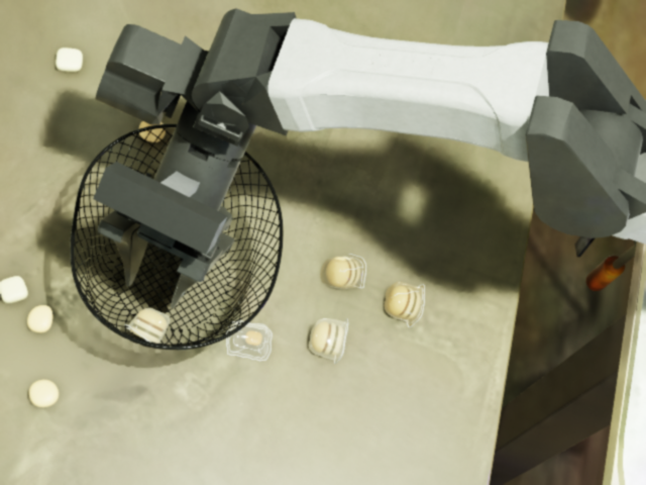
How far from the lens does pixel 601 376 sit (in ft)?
3.734

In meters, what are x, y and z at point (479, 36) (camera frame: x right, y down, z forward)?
(0.166, -0.217, 1.162)

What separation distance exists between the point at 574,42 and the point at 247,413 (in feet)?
1.466

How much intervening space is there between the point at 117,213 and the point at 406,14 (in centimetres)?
45.5

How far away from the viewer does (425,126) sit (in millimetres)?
741

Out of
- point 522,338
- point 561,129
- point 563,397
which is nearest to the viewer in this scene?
point 561,129

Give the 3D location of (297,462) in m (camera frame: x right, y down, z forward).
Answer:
(-0.022, 0.191, 0.958)

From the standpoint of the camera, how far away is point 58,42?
1076mm

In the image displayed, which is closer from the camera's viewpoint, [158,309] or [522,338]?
[158,309]

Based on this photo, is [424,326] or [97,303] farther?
[424,326]

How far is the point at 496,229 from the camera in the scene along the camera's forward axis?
1078 millimetres

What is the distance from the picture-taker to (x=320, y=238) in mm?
1043

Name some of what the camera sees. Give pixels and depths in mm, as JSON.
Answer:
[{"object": "wrapped food", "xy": [152, 328], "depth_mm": 949}, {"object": "black wire basket", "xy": [254, 313], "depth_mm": 891}]

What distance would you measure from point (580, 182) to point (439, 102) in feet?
0.341

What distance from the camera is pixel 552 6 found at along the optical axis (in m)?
1.194

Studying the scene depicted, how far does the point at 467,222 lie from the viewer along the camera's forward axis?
42.35 inches

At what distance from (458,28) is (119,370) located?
50.6 centimetres

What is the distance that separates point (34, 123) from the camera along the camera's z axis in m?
1.039
